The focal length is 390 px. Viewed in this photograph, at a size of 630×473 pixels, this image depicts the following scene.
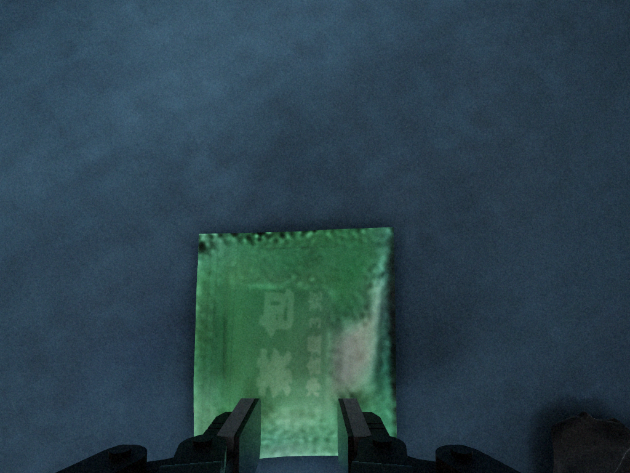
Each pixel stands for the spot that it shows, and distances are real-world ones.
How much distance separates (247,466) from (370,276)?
0.086m

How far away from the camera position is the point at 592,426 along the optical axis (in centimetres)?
15.5

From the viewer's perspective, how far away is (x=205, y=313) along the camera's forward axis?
171 millimetres

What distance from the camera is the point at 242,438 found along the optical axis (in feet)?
0.363

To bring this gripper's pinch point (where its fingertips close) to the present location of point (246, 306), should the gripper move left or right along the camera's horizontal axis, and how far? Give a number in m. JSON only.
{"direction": "left", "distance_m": 0.024}

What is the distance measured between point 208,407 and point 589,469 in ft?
0.508

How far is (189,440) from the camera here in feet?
0.334

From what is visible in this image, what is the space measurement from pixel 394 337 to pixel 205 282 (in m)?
0.087

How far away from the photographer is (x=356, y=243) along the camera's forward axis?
0.568 feet

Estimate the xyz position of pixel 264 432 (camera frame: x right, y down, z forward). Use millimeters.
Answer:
(-21, 82, 162)

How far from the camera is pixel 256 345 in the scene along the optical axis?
0.162m

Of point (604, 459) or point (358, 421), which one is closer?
point (358, 421)

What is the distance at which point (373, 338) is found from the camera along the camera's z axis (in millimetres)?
166

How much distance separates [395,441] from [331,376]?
0.061 metres

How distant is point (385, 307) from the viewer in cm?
17.1

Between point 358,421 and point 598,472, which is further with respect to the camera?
point 598,472

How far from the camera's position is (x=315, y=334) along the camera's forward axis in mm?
161

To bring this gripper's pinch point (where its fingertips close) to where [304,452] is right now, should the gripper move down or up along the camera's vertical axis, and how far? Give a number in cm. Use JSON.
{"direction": "down", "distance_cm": 2.3}

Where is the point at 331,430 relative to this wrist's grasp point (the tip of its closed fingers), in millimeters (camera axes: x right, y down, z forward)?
(13, 12, 27)

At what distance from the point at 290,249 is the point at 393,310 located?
0.173 ft

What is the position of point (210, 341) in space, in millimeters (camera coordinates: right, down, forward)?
(-45, 46, 169)

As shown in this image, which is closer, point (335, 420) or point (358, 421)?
point (358, 421)

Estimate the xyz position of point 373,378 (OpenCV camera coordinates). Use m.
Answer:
(0.025, 0.060, 0.165)

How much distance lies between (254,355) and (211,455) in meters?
0.069

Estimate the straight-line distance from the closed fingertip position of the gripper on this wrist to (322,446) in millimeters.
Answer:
37
